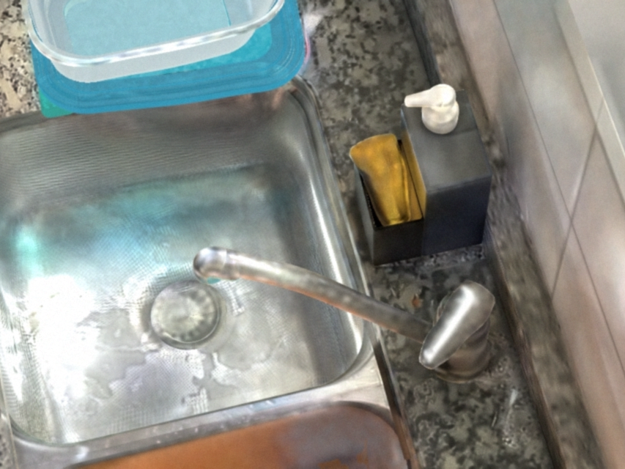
The camera is separated from the spot at pixel (82, 424) by 1.73 m.
From the look of it, the yellow sponge @ (376, 167) is 1.55 m from the camera.
The estimated depth of the spot at pixel (47, 399) from the camera is 1.74 m.
